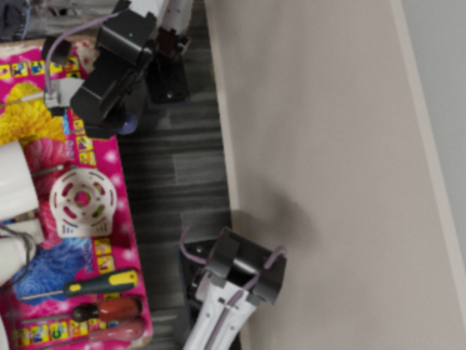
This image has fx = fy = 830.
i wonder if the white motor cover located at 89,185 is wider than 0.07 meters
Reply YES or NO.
YES

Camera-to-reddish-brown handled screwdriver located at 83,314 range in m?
1.4 meters

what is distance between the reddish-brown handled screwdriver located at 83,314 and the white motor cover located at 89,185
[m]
0.2 meters

